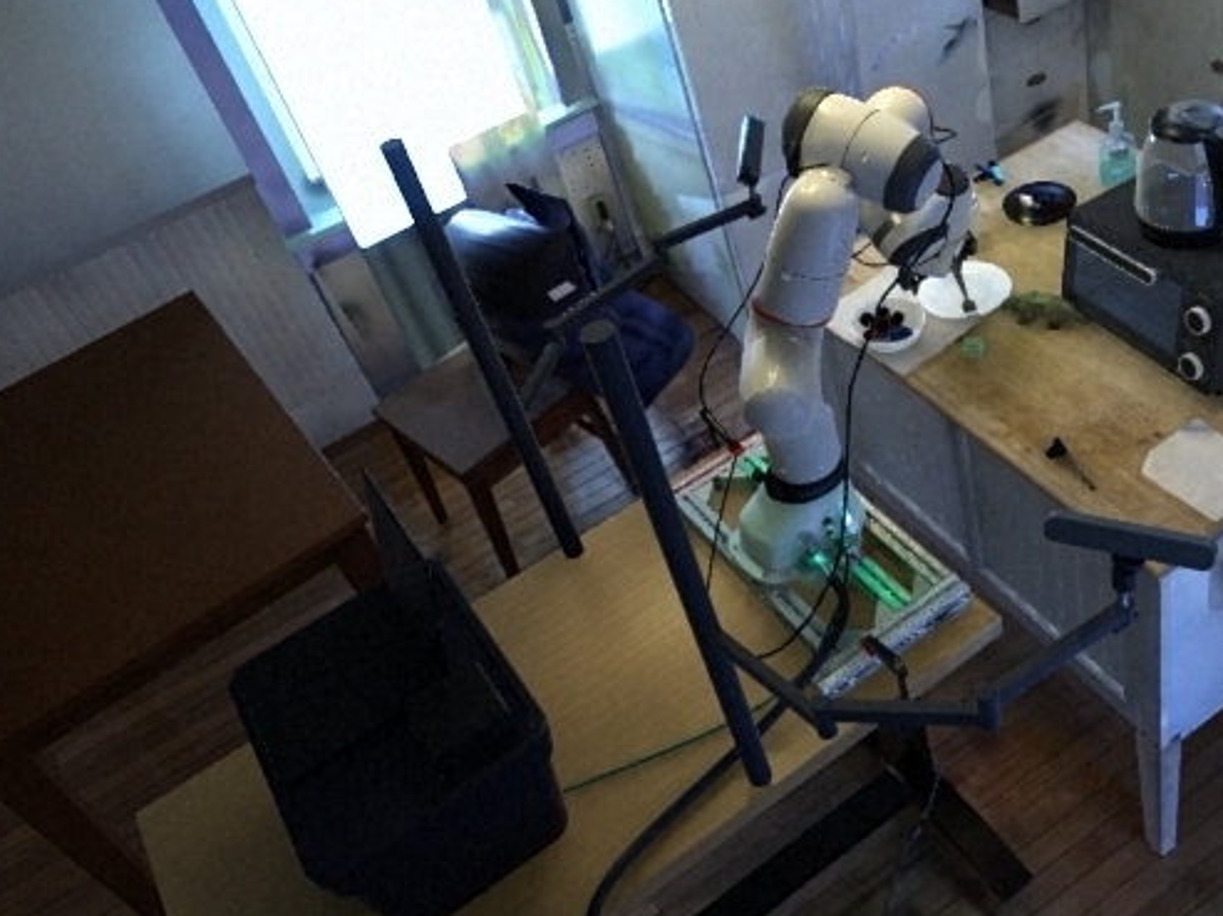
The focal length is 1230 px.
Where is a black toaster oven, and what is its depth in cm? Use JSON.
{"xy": [1191, 306], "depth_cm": 193.0}
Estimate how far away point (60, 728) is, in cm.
232.3
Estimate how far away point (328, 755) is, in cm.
157.5
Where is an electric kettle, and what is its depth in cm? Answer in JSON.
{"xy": [1187, 137], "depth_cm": 186.1}
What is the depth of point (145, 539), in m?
2.557
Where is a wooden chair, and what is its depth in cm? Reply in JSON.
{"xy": [450, 415], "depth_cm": 313.4}
